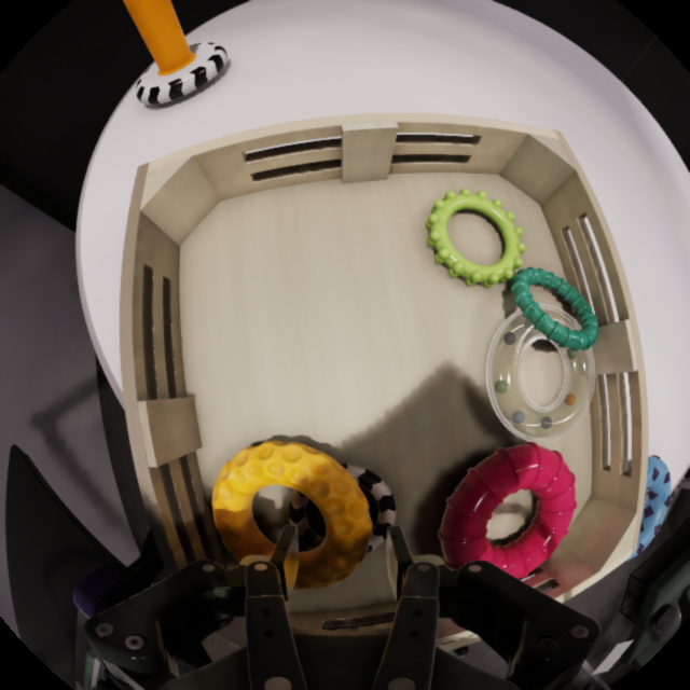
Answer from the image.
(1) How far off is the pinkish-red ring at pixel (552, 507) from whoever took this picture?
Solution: 13.3 cm
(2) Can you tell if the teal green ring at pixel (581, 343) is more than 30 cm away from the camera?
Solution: no
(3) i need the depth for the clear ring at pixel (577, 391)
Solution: 14.5 cm
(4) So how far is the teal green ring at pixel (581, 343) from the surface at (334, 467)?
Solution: 14.4 cm
